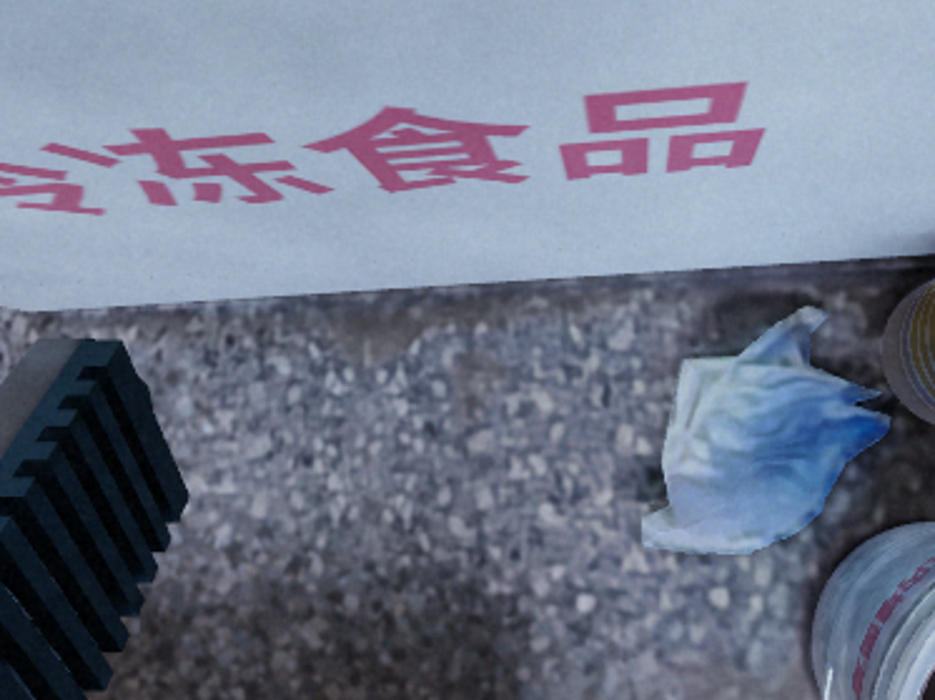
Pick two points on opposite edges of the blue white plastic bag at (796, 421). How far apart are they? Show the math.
Actual size ≈ 23.4 cm
Opposite edges: (664, 478), (873, 389)
Apparent size = √((873 − 664)² + (478 − 389)²) = 227 px
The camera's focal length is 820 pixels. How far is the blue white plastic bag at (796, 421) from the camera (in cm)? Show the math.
Depth = focal length × actual size / apparent size = 820 × 23.4 / 227 = 84.5 cm
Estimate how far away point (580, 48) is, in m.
0.362
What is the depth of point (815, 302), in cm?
87.7
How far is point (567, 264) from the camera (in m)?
0.799
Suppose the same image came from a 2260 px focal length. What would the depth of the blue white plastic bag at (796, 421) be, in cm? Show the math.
Depth = focal length × actual size / apparent size = 2260 × 23.4 / 227 = 233.0 cm
